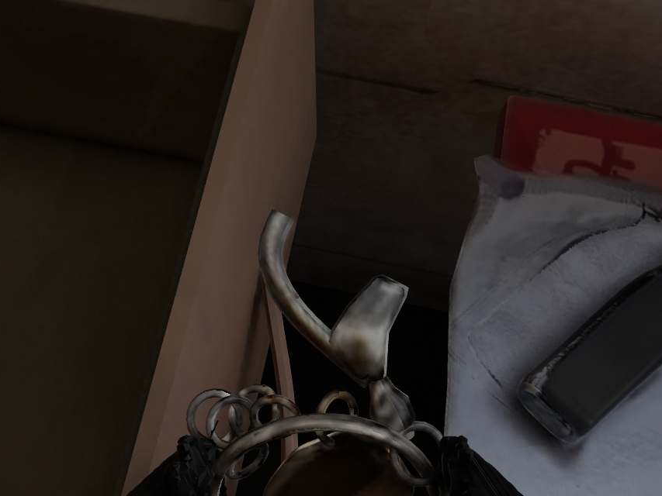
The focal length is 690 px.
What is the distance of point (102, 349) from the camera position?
0.264m

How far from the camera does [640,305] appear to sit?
26.9 cm

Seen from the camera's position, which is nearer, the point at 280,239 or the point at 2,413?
the point at 280,239

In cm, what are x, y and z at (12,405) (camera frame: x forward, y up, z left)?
(25.8, -5.9, 12.0)

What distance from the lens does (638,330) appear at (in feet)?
0.874

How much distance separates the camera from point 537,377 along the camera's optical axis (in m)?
0.263

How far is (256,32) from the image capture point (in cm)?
15.8

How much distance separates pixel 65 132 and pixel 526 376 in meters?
0.212

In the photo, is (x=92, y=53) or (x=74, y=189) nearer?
(x=92, y=53)

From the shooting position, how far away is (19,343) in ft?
0.869

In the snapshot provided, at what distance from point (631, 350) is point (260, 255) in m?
0.211

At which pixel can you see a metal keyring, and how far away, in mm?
(363,335), 97 mm

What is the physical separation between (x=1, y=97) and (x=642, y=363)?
267mm

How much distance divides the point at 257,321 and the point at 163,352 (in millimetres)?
104

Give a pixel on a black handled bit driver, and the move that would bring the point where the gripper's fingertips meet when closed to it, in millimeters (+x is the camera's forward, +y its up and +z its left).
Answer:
(592, 393), offset (162, -23, -100)

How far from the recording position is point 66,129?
282 millimetres

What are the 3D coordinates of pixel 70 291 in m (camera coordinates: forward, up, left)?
(0.271, -0.017, 0.103)

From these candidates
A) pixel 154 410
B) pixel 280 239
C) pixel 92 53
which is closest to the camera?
pixel 280 239

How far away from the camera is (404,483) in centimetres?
9.6
